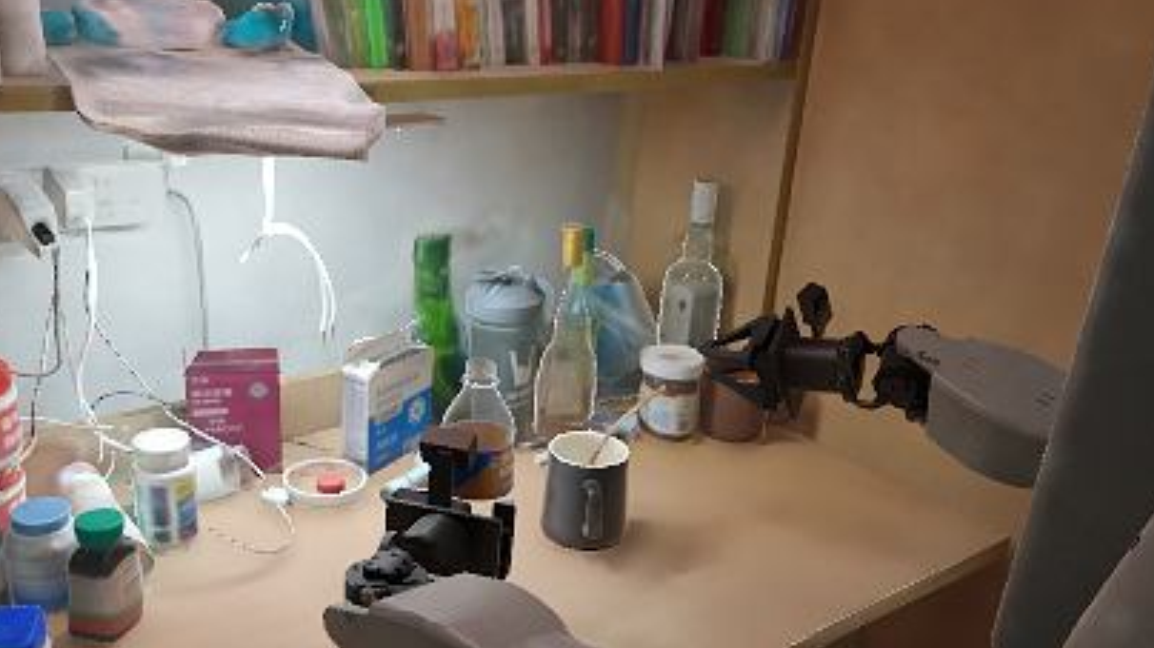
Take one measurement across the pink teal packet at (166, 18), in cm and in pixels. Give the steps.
Physical size ≈ 12.7 cm
Edge pixels: (74, 18), (224, 18)
Size in the image = 224 - 74 = 150 px
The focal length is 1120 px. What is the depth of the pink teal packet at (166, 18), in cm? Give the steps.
Distance = focal length · physical size / size in the image = 1120 · 12.7 / 150 = 94.8 cm
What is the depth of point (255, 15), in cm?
101.2
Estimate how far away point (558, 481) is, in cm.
119.4
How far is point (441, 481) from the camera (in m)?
0.918
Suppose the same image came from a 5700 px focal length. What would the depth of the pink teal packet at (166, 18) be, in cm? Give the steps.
Distance = focal length · physical size / size in the image = 5700 · 12.7 / 150 = 482.6 cm
